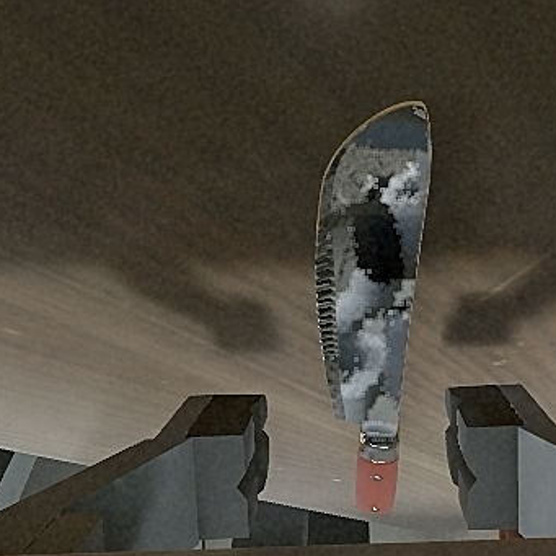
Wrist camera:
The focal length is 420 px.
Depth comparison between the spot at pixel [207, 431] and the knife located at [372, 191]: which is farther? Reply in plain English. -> In this photo, of the spot at pixel [207, 431] and the knife located at [372, 191], the more distant one is the spot at pixel [207, 431].
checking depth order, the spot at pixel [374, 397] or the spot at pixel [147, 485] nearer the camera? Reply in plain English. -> Between the spot at pixel [374, 397] and the spot at pixel [147, 485], the one closer to the camera is the spot at pixel [147, 485].
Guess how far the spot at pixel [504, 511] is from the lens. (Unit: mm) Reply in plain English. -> The distance between the camera and the spot at pixel [504, 511] comes out to 70 mm.
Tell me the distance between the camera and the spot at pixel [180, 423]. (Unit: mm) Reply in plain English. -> The spot at pixel [180, 423] sits 81 mm from the camera.
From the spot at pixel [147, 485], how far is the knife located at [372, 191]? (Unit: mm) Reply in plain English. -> The distance of the spot at pixel [147, 485] from the knife located at [372, 191] is about 53 mm.
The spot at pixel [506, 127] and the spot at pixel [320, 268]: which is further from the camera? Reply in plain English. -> Of the spot at pixel [506, 127] and the spot at pixel [320, 268], the camera is farther from the spot at pixel [320, 268].
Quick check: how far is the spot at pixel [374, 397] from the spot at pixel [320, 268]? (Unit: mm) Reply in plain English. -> Measured point to point, the spot at pixel [374, 397] and the spot at pixel [320, 268] are 54 mm apart.
